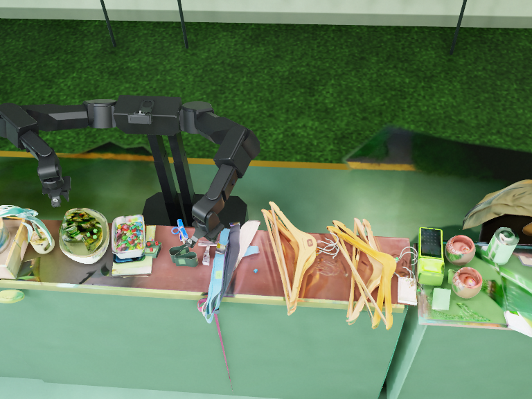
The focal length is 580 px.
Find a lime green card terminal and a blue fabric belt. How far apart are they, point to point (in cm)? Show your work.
Lime green card terminal: pixel (430, 247), depth ~ 214.3 cm
Blue fabric belt: pixel (223, 240), depth ~ 224.4 cm
Offset across the image ~ 77.0 cm
Depth offset = 224.4 - 214.3 = 10.1 cm
Straight-line distance = sqrt(offset across the image**2 + depth offset**2) = sqrt(77.0**2 + 10.1**2) = 77.7 cm
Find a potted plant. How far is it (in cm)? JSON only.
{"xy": [45, 240], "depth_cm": 221.9}
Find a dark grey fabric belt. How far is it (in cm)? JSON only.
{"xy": [235, 229], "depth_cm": 227.7}
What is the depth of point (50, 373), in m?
2.93
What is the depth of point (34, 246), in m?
2.21
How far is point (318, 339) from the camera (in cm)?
235.7
